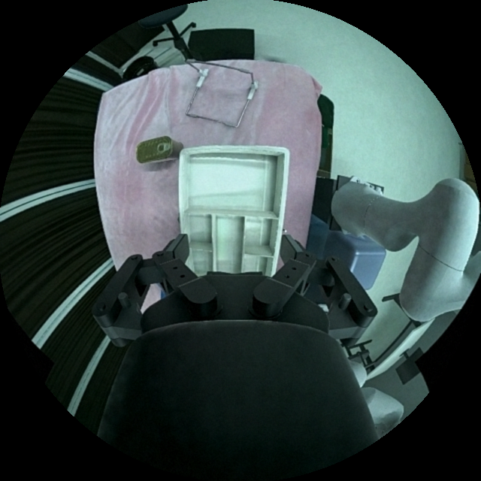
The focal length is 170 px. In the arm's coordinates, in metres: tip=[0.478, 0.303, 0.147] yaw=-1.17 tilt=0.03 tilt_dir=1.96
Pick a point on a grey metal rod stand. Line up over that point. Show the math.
Grey metal rod stand: pixel (249, 97)
Going straight down, the gripper lands at: (236, 214)
Offset right in the image ≈ 0.023 m
Offset up in the image ≈ 0.273 m
Image right, in the arm's axes = (cos(yaw), sin(yaw)) = (cos(-1.17), sin(-1.17)) = (0.390, -0.921)
Image up, in the arm's axes = (-sin(yaw), cos(yaw)) = (0.921, 0.390)
Move = offset right × image right + offset up × image up = 0.023 × (0.390, -0.921) + 0.273 × (0.921, 0.390) = (0.260, 0.085) m
Goal = tip + move = (0.478, 0.303) + (0.260, 0.085) = (0.738, 0.388) m
Distance to move = √(0.260² + 0.085²) = 0.274 m
Lined up before moving (within 0.02 m)? 0.274 ≥ 0.02, so no
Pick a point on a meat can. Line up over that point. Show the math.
Meat can: pixel (155, 147)
Going straight down, the gripper lands at: (236, 214)
Offset right in the image ≈ -0.189 m
Offset up in the image ≈ 0.130 m
Image right, in the arm's axes = (cos(yaw), sin(yaw)) = (cos(-1.17), sin(-1.17)) = (0.390, -0.921)
Image up, in the arm's axes = (-sin(yaw), cos(yaw)) = (0.921, 0.390)
Move = offset right × image right + offset up × image up = -0.189 × (0.390, -0.921) + 0.130 × (0.921, 0.390) = (0.046, 0.225) m
Goal = tip + move = (0.478, 0.303) + (0.046, 0.225) = (0.524, 0.528) m
Distance to move = √(0.046² + 0.225²) = 0.230 m
Lined up before moving (within 0.02 m)? 0.230 ≥ 0.02, so no
